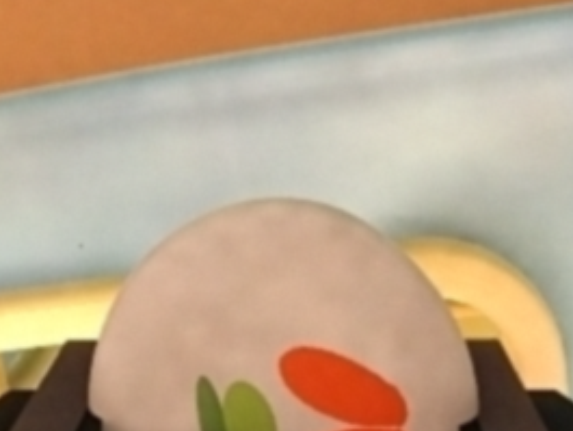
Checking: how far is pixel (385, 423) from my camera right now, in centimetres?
I'd say 7.0 cm.
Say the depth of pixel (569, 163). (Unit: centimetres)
Looks like 13.2 cm.
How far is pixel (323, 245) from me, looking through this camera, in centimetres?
That's 7.4 cm.
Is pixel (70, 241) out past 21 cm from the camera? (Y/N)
N
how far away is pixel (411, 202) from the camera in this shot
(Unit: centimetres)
Its depth is about 13.4 cm.
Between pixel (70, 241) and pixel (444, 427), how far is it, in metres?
Straight line: 0.080 m.
